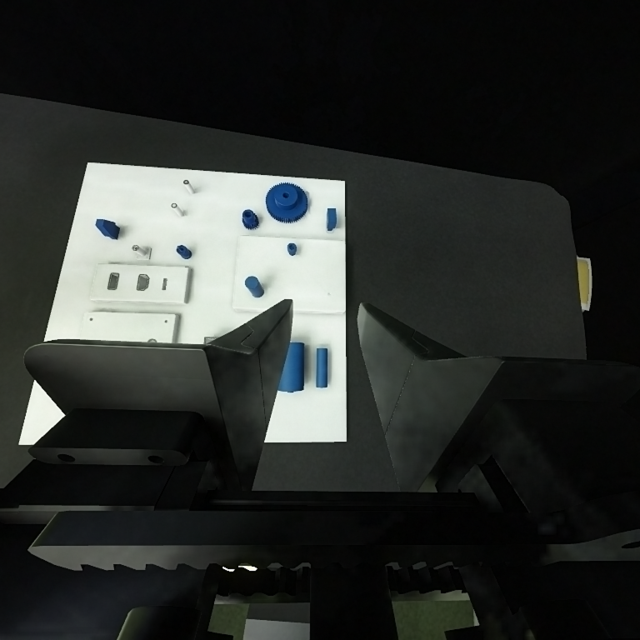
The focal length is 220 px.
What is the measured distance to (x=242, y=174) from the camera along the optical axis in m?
0.340

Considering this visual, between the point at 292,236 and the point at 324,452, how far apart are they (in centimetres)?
30.2

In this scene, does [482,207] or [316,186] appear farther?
[482,207]

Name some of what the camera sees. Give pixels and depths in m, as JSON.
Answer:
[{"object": "thin long blue rod", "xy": [323, 352], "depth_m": 0.285}]

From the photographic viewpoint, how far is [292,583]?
4.0 cm

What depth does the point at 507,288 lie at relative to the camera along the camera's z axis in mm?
345

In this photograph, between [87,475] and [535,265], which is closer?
[87,475]

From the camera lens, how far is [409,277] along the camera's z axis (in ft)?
1.102

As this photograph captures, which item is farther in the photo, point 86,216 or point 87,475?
point 86,216

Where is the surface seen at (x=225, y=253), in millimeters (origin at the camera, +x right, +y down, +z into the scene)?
(-135, -95, 315)

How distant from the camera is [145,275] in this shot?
0.292 m

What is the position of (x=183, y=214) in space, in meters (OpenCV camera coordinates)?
(-0.198, -0.153, 0.320)

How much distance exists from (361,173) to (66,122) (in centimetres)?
46.6

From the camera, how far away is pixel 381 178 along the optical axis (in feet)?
1.196

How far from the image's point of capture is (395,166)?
0.371 m

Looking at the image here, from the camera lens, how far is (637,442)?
3.5cm

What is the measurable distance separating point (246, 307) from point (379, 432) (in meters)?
0.242

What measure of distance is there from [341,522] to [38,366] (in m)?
0.050
